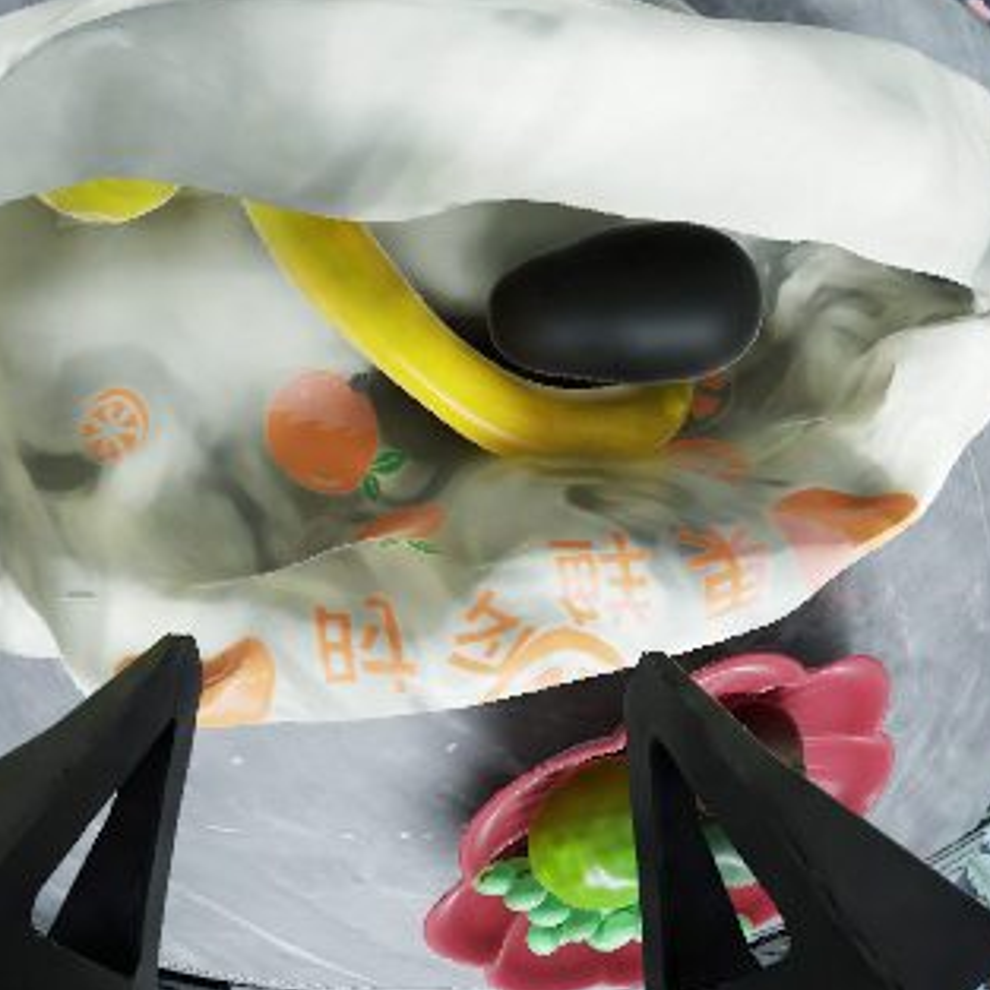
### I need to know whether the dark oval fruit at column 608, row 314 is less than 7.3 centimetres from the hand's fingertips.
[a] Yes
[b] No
b

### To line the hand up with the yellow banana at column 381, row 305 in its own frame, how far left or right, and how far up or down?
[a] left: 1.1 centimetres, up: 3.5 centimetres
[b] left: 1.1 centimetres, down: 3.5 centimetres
a

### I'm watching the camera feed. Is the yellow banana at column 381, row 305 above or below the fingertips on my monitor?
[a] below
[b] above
b

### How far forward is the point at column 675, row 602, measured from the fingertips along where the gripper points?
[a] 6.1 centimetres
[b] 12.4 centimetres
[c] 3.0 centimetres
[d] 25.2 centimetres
c

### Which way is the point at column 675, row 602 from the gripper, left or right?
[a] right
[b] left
a

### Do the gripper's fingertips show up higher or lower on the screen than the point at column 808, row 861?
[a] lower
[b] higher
b

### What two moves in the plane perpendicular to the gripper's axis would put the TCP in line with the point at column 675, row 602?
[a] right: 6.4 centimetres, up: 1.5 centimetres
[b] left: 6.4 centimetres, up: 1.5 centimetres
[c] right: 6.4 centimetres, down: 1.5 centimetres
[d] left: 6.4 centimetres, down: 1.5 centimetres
c

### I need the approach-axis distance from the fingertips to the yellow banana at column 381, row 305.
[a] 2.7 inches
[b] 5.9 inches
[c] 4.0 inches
c

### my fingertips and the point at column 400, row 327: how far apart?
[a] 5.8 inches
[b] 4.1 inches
b

